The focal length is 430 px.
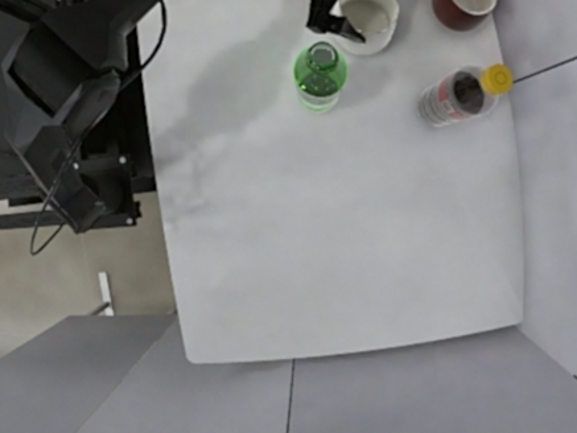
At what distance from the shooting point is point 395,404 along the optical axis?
0.53 meters

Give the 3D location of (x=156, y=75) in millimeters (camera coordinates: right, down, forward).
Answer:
(-206, -221, 631)

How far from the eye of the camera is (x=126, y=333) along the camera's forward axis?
3.614 ft

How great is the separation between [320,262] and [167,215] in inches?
9.79

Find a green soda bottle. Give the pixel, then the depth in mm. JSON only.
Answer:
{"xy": [312, 69], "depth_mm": 403}

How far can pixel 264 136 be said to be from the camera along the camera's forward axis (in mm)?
636

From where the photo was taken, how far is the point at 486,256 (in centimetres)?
64.3

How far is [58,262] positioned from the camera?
1467 millimetres

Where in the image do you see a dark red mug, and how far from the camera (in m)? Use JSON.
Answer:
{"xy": [457, 5], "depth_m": 0.515}

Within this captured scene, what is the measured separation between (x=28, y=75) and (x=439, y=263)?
1.976 feet

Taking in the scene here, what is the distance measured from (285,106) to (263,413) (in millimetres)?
444

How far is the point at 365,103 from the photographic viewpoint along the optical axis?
2.045 feet

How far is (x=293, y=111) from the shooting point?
62.9 centimetres

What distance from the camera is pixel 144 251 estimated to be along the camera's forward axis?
144.3 cm

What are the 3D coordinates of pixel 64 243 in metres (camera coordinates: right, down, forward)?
(-0.833, 0.112, 1.456)

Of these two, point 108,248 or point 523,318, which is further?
point 108,248

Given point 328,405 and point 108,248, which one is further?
point 108,248

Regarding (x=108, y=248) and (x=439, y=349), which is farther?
(x=108, y=248)

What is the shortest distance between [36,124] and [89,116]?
0.156 feet

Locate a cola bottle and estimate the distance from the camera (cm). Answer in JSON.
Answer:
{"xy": [454, 95], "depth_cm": 44.7}
